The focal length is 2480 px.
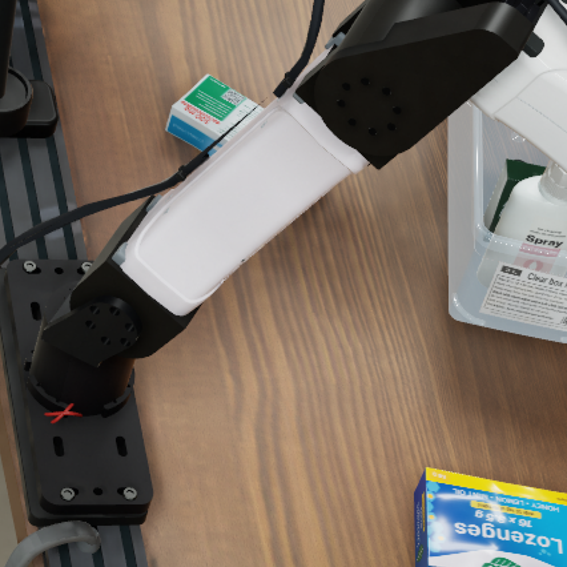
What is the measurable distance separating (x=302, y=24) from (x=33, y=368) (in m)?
0.48

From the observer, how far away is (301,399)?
165.3 centimetres

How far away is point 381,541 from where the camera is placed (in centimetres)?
158.9

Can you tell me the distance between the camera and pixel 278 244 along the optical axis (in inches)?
68.75

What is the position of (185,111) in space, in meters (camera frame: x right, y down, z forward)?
(-0.070, -0.124, 1.777)

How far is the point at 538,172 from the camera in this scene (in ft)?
5.82

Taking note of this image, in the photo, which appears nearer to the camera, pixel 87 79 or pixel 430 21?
pixel 430 21

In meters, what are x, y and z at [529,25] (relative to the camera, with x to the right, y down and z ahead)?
(0.122, -0.128, 1.234)

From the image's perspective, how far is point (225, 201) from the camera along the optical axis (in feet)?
4.55

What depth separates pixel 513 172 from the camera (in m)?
1.76

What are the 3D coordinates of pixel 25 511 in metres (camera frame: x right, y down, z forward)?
(-0.160, 0.141, 1.534)

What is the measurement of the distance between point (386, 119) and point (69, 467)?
1.184ft

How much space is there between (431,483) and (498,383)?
137mm

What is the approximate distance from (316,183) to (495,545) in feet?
1.10

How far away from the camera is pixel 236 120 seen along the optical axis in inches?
70.11

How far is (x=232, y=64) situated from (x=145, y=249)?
45.9 cm

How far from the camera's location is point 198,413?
162.3cm

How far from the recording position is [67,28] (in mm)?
1843

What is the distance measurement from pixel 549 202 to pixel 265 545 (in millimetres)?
321
